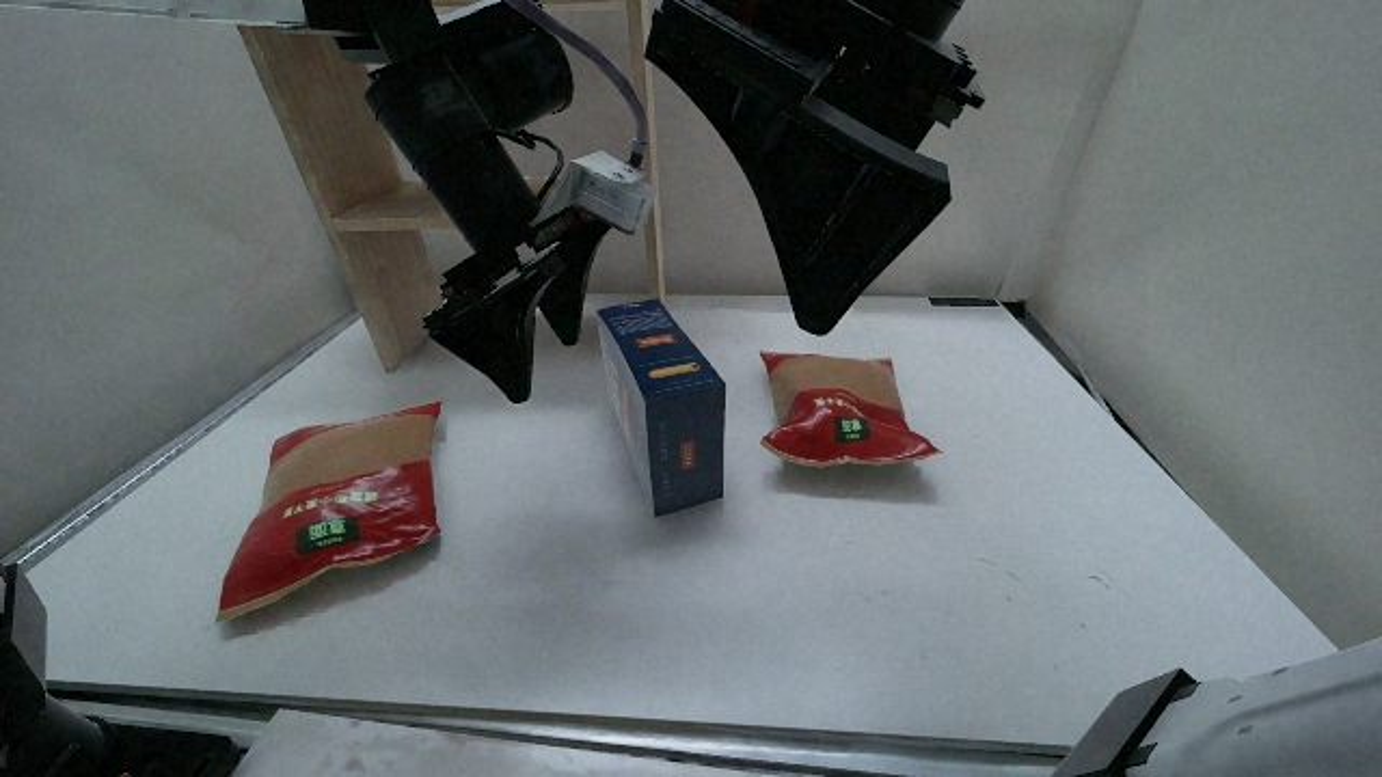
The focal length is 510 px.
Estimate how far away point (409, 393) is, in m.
0.69
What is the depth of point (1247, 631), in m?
0.40
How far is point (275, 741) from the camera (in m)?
0.34
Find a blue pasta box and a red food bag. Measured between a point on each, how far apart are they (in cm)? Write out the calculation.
Blue pasta box: at (668, 398), depth ≈ 42.8 cm
Red food bag: at (864, 393), depth ≈ 57.0 cm
Offset across the image ≈ 21.4 cm
Depth offset = 57.0 - 42.8 = 14.2 cm
Distance = √(offset across the image² + depth offset²) = √(21.4² + 14.2²) = 25.7 cm
